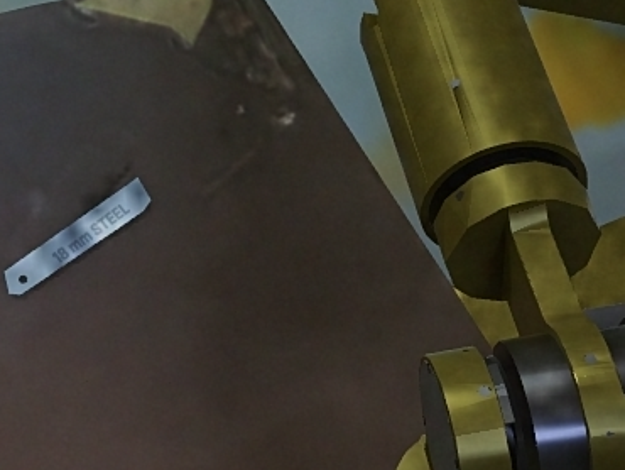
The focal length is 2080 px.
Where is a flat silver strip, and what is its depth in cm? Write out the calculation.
Pixel: (29, 266)
Opposite edges: (8, 287), (145, 191)
Span in pixels = √((145 − 8)² + (287 − 191)²) = 167 px
Real span ≈ 9.3 cm
Depth = focal length × real span / span in pixels = 2080 × 9.3 / 167 = 115.8 cm
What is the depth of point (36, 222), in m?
1.137
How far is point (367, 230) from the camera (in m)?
1.148
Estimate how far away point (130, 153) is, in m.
1.154
